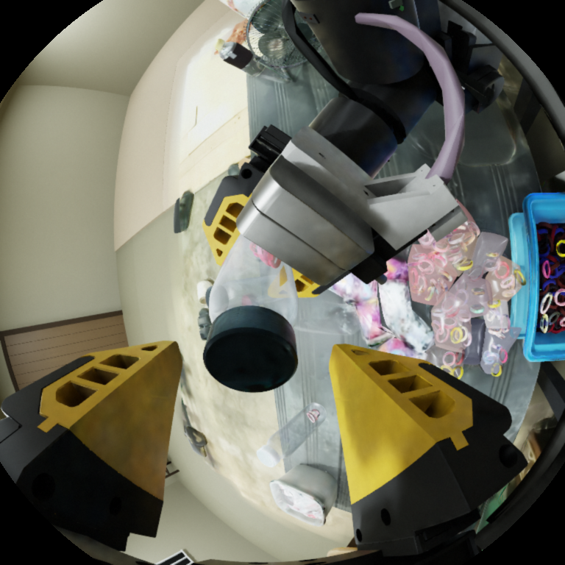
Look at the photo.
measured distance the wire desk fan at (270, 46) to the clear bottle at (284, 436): 65.0 cm.
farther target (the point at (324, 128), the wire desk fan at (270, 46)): The wire desk fan at (270, 46).
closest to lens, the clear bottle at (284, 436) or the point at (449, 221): The point at (449, 221).
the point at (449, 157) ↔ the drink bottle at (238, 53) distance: 53.2 cm.
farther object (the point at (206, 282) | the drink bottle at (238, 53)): The point at (206, 282).
